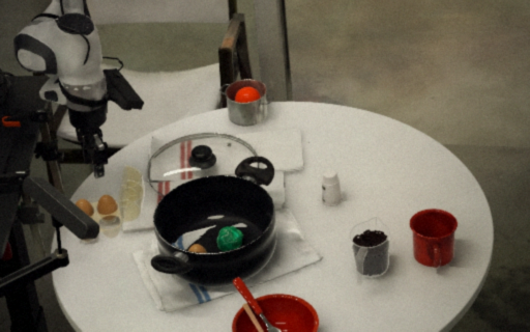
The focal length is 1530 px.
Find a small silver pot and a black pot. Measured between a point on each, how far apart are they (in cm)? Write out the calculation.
Small silver pot: at (241, 113), depth ≈ 339.5 cm
Black pot: at (192, 214), depth ≈ 314.4 cm
Difference across the image ≈ 23.7 cm
Depth difference = 339.5 - 314.4 = 25.1 cm
Straight-line distance = sqrt(difference across the image^2 + depth difference^2) = sqrt(23.7^2 + 25.1^2) = 34.5 cm
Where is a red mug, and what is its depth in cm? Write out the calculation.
Location: (429, 242)
Edges: (433, 208), (433, 267)
Size in pixels = 267 - 208 = 59 px
Physical size ≈ 11.8 cm
Distance = focal length * physical size / size in pixels = 1530 * 11.8 / 59 = 306.0 cm
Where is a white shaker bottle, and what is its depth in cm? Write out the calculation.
Location: (329, 188)
Edges: (332, 169), (332, 206)
Size in pixels = 206 - 169 = 37 px
Physical size ≈ 7.9 cm
Distance = focal length * physical size / size in pixels = 1530 * 7.9 / 37 = 326.7 cm
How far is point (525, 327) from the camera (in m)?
3.84
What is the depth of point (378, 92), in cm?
470.5
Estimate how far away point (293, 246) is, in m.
3.07
